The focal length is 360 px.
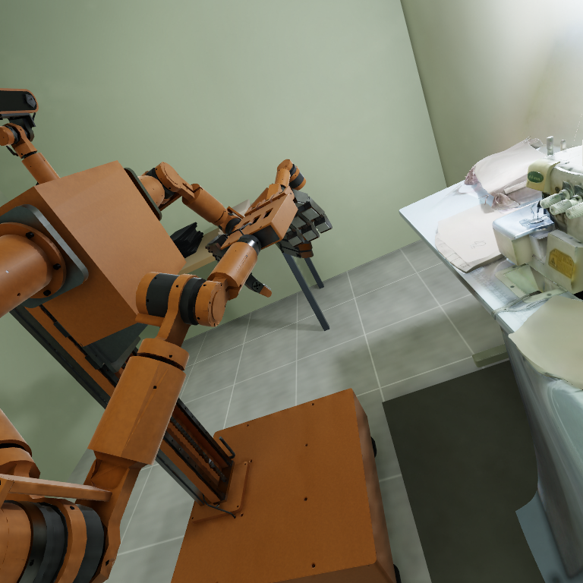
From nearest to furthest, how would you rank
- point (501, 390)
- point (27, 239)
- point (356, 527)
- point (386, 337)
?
point (27, 239)
point (356, 527)
point (501, 390)
point (386, 337)

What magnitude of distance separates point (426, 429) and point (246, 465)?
2.346 feet

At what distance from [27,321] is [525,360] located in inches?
42.65

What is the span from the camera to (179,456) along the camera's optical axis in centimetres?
102.9

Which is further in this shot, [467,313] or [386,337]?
[386,337]

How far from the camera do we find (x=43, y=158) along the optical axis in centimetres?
72.0

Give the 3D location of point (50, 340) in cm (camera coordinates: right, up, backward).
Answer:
(-59.9, -12.2, -88.7)

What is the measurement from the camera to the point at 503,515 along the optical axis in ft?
3.496

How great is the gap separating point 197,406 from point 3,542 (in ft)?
7.076

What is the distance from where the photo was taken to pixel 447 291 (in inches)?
82.35

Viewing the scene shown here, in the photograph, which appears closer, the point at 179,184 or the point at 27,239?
the point at 27,239

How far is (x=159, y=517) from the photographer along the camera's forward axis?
1679 millimetres

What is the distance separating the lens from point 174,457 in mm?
1030

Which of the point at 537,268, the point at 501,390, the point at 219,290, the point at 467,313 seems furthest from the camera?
the point at 467,313

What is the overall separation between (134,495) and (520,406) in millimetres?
1878

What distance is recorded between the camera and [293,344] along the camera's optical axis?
2.382 metres

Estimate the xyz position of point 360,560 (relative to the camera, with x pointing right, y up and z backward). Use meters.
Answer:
(0.166, -0.644, -0.854)

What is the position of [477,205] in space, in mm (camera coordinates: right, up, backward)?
(574, 266, -1103)

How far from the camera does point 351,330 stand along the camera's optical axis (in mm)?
2205

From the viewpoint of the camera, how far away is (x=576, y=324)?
58.0 centimetres

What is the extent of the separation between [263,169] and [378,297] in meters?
1.217

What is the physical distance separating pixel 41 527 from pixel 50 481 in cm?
4.9

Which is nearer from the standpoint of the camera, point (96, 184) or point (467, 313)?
point (96, 184)
